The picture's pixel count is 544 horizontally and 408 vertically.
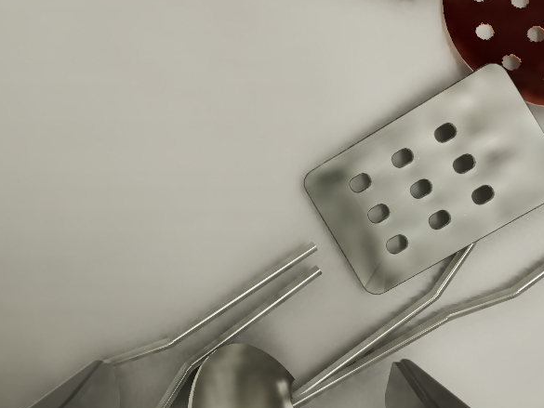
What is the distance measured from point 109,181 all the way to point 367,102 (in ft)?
0.178

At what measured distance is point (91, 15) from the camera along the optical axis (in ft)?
0.455

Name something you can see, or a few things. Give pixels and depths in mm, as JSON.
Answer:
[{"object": "slotted metal spatula", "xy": [484, 107], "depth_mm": 136}]

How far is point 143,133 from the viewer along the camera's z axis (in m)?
0.138

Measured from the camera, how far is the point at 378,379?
0.140 metres

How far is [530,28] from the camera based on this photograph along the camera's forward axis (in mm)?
146

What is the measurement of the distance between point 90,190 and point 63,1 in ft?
0.125

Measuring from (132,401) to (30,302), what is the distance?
27 millimetres

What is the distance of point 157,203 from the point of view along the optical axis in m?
0.138

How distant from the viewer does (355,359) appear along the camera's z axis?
0.449 feet

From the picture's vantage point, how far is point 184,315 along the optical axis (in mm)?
137

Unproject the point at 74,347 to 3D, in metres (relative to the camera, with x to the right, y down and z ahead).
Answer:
(-0.038, 0.027, 0.135)

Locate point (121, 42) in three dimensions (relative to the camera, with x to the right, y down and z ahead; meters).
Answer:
(-0.030, -0.032, 0.139)

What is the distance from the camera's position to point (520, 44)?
0.144 metres

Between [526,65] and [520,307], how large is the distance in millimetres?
49
